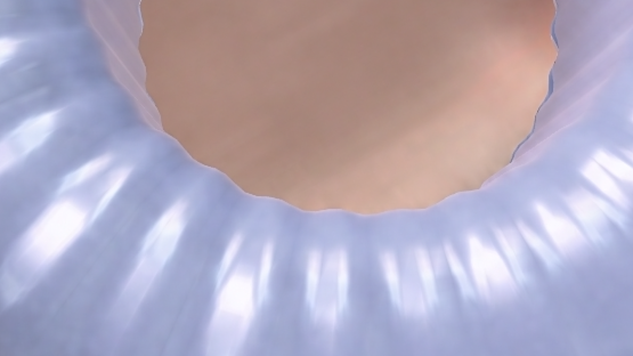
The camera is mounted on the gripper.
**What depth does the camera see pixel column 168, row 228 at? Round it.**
Depth: 7 cm.

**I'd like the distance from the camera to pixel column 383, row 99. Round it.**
It's about 20 cm away.

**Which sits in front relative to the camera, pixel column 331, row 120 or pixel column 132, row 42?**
Pixel column 132, row 42.

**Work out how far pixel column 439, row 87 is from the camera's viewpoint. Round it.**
20 cm.

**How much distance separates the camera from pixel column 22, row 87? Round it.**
About 7 cm from the camera.

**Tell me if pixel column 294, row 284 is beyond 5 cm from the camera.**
Yep

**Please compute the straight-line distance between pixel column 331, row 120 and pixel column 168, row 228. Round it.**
They're about 13 cm apart.

